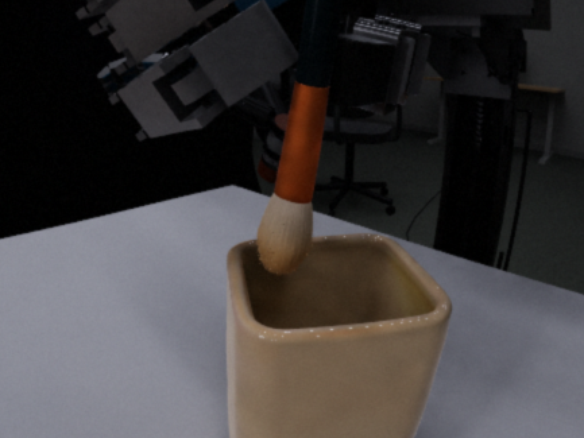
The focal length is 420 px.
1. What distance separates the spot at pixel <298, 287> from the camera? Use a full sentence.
From the lens, the spot at pixel <298, 287> is about 213 mm away.
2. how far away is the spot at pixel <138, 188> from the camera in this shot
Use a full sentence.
The camera's distance to the spot at pixel <138, 188> comes out to 1438 mm.
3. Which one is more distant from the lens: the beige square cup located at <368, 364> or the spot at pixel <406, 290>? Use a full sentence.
Depth comparison of the beige square cup located at <368, 364> and the spot at pixel <406, 290>: the farther is the spot at pixel <406, 290>.
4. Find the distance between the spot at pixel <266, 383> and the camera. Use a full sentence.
The spot at pixel <266, 383> lies at roughly 135 mm from the camera.
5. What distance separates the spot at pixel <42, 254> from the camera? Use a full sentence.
Relative to the camera, the spot at pixel <42, 254> sits at a depth of 403 mm.
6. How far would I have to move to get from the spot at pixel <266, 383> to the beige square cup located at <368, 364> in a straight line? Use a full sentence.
The actual distance between the spot at pixel <266, 383> and the beige square cup located at <368, 364> is close to 34 mm.
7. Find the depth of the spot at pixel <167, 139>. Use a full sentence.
Looking through the camera, the spot at pixel <167, 139> is about 1449 mm away.
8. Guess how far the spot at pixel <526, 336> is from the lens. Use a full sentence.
The spot at pixel <526, 336> appears at a camera distance of 299 mm.
